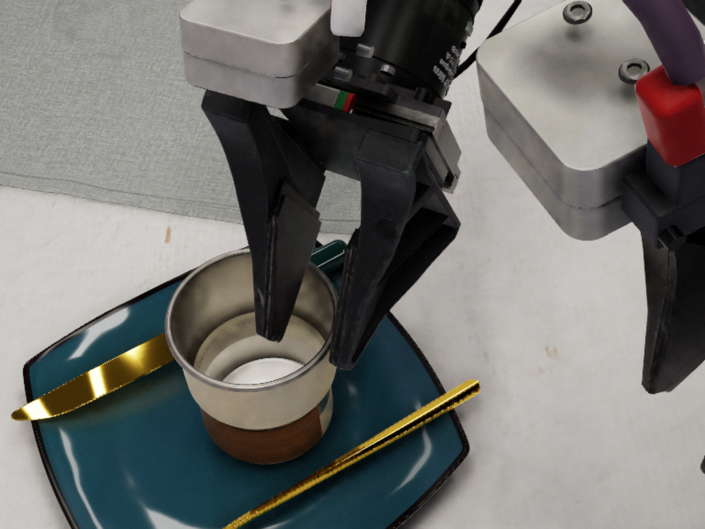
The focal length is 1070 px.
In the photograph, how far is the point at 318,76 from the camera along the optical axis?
35.3 centimetres

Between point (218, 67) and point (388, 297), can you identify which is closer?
point (218, 67)

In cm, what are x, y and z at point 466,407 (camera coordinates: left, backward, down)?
(-5.9, -54.8, 7.3)

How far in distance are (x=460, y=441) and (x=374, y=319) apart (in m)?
0.087

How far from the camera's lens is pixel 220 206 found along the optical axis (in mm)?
642

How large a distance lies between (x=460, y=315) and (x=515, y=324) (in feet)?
0.099

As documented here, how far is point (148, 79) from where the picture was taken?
71.7cm

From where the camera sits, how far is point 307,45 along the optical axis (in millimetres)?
336

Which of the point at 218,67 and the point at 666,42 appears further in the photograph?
the point at 218,67

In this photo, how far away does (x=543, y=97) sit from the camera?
20.9 cm

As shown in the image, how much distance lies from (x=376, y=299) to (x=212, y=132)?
26.1 cm

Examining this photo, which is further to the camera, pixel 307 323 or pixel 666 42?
pixel 307 323

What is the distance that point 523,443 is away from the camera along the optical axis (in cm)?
53.4

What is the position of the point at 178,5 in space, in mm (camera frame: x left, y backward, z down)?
(124, -764, -185)

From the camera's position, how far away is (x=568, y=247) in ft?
1.999

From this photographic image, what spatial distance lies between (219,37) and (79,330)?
275 millimetres

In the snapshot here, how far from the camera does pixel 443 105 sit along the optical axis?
38.9 centimetres
